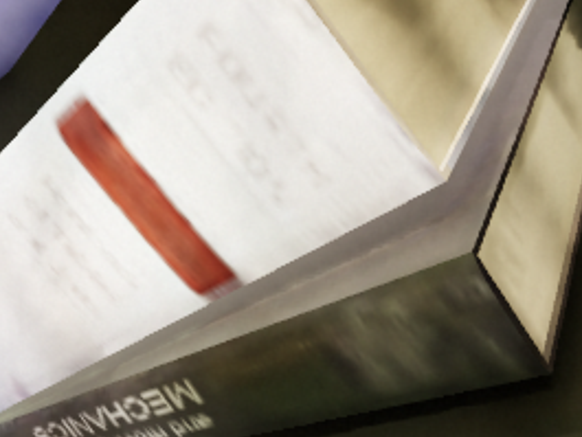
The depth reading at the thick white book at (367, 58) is twelve centimetres.
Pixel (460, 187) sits fourteen centimetres from the camera.
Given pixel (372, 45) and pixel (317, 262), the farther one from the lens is pixel (317, 262).
